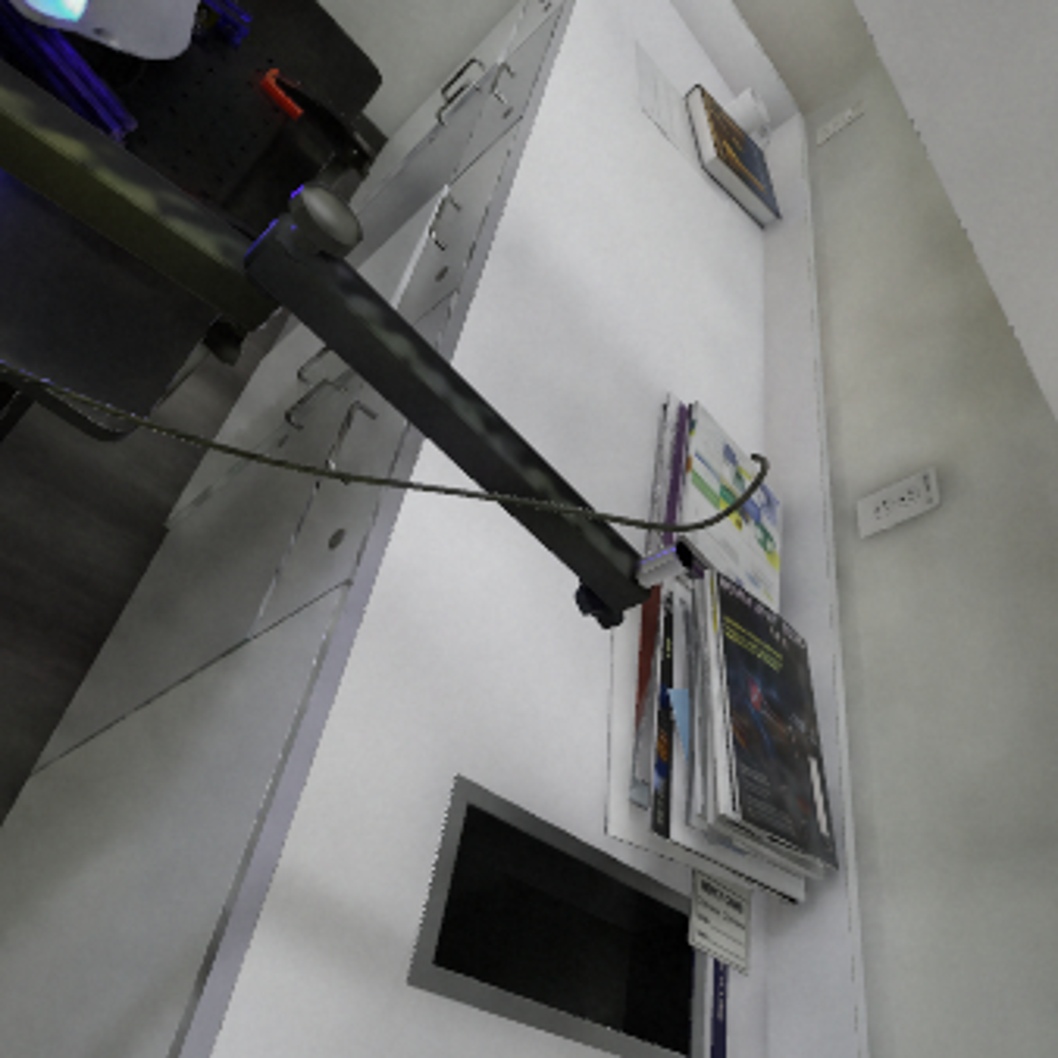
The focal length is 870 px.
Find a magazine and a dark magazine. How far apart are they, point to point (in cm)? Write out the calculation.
Magazine: pixel (658, 759), depth ≈ 85.5 cm
Dark magazine: pixel (774, 702), depth ≈ 94.0 cm
Gap across the image ≈ 13.6 cm
Depth gap = 94.0 − 85.5 = 8.5 cm
Distance = √(gap across the image² + depth gap²) = √(13.6² + 8.5²) = 16.0 cm
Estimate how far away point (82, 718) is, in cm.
110.8
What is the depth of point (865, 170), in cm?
177.9
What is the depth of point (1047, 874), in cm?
83.8
